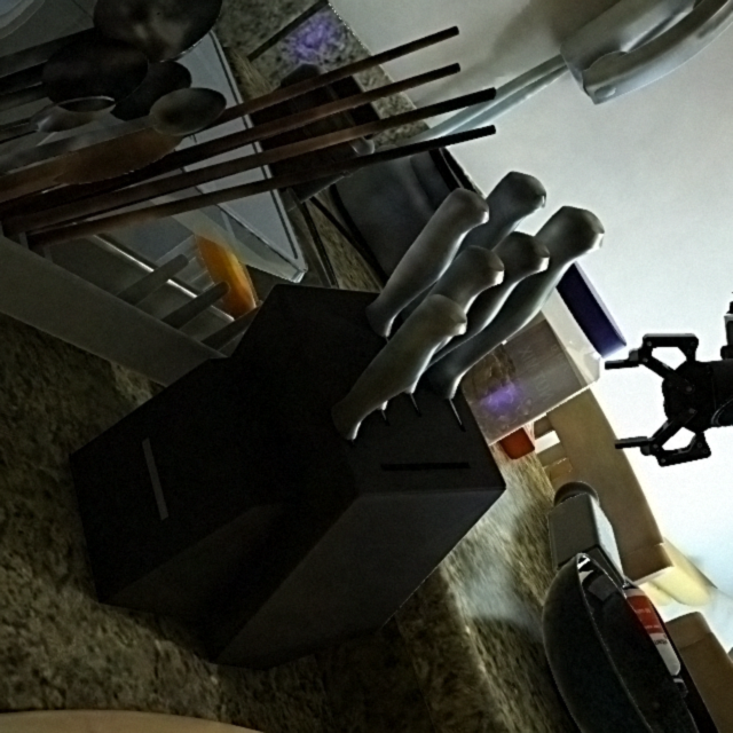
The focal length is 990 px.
### Estimate how far from the lens the telephone handset at (605, 81) is.
112.0cm

### Tell me how far into the scene the surface at (6, 609) sits, measured from the camera.
47.0cm

### closer one? the spoon at (109, 56) / the surface at (483, 32)
the spoon at (109, 56)

### Is distance camera to the knife at (408, 356) smaller than 70cm? Yes or no?
yes

### Estimate how far from the lens the chopstick at (159, 212) is.
50.0cm

